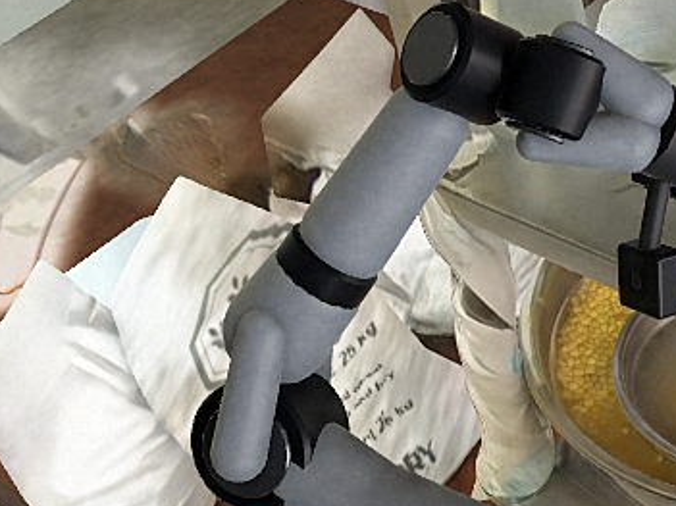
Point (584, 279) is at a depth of 1.66 m.
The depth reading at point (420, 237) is 2.60 m.
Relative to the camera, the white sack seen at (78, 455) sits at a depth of 2.42 m.
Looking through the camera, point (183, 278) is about 2.36 m away.
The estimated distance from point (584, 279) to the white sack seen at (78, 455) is 1.04 m.
